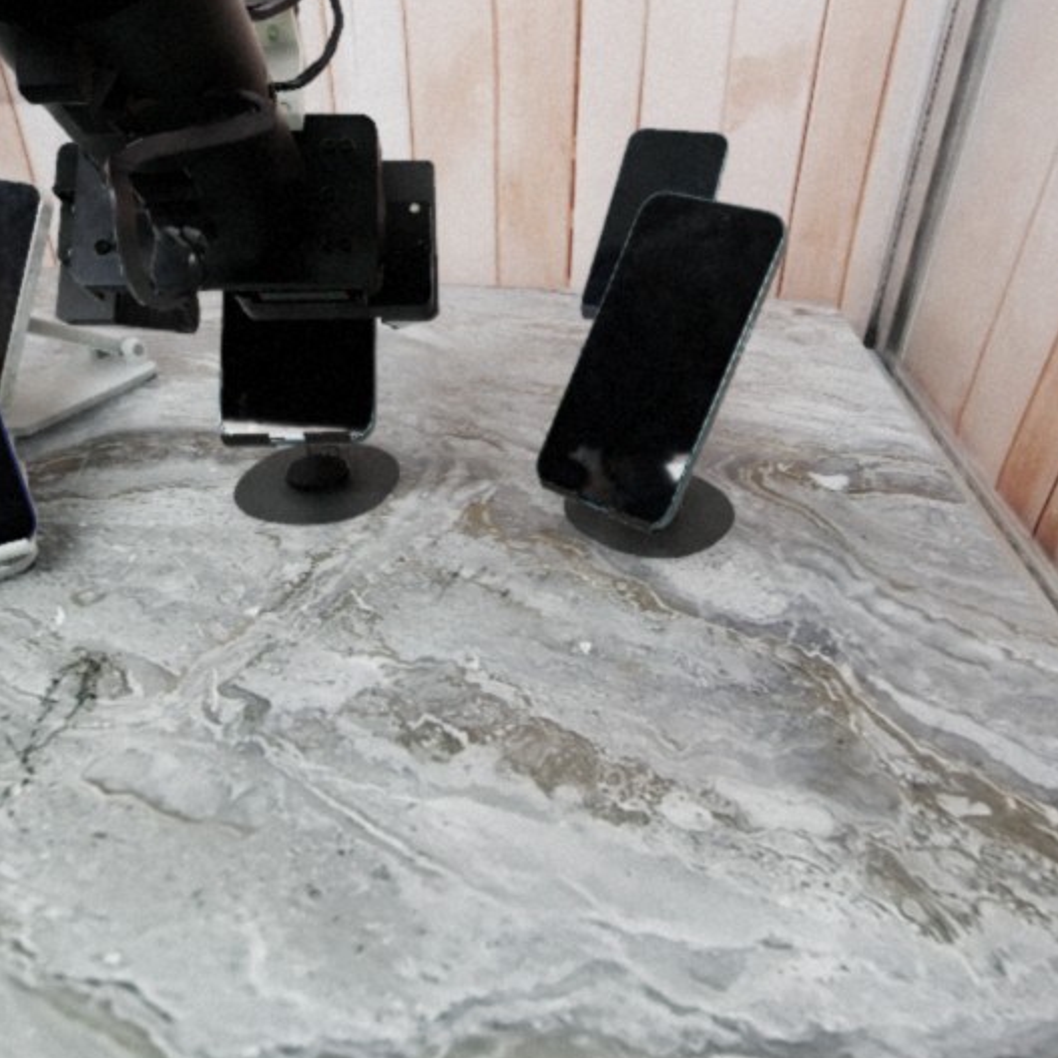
What's the distance from my viewpoint to the black phone at (619, 410), in inches? No need to be exact.
14
Of the dark phone stand at (360, 472) and the white phone stand at (63, 390), which has the smaller depth?
dark phone stand
